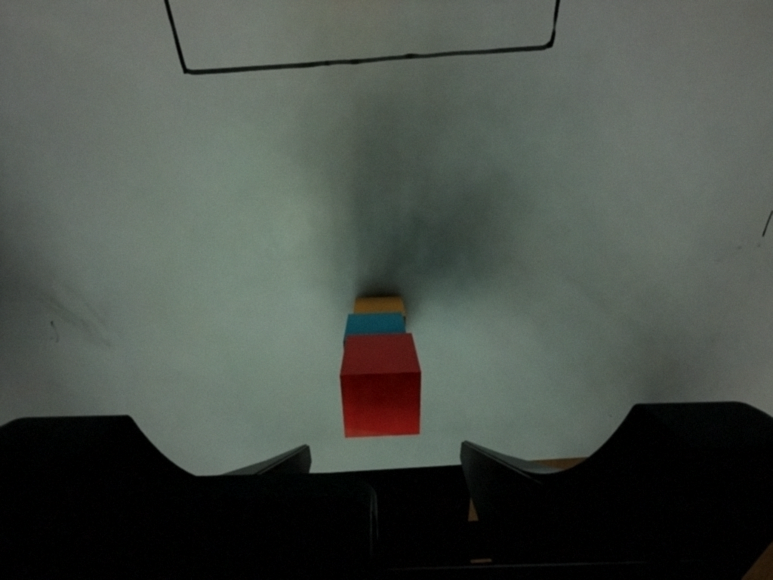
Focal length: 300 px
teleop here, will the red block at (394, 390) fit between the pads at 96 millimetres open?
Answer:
Yes.
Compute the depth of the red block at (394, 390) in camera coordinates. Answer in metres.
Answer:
About 0.151 metres from the camera.
